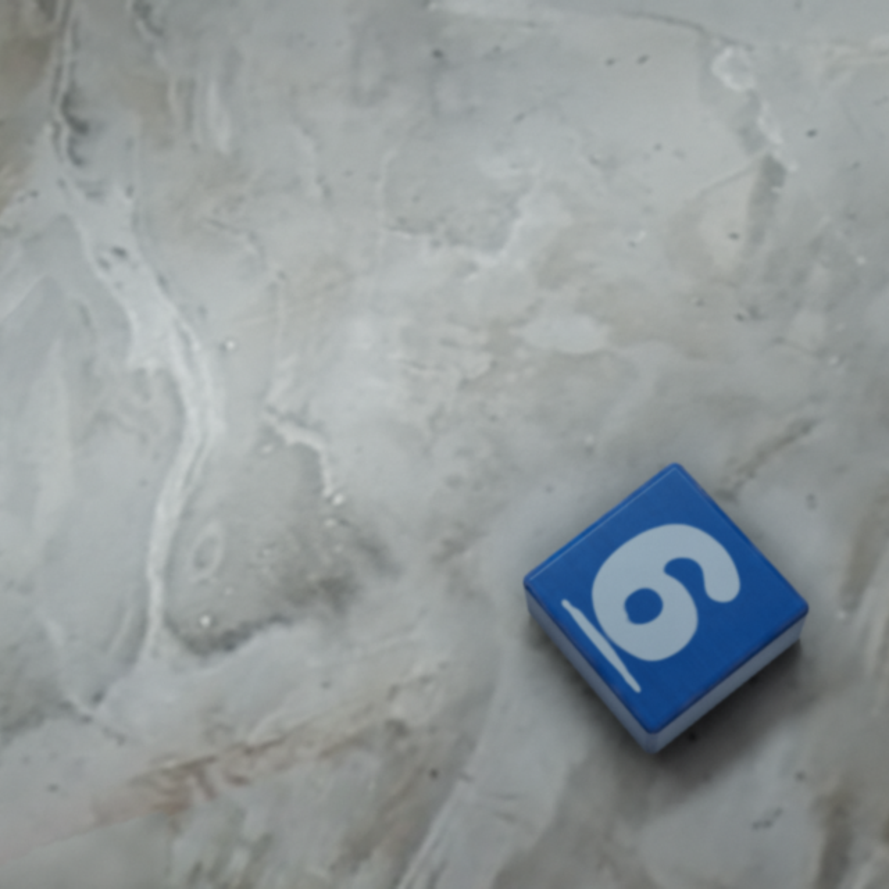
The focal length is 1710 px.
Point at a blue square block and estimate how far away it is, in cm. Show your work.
Position in the image: (661, 624)
Edges: (595, 520), (736, 689)
Span in the image = sqrt((736 - 595)^2 + (689 - 520)^2) = 220 px
Actual span: about 2.9 cm
Distance from the camera = focal length * actual span / span in the image = 1710 * 2.9 / 220 = 22.5 cm
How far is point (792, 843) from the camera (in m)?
0.230
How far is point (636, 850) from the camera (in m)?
0.233
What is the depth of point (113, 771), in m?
0.246
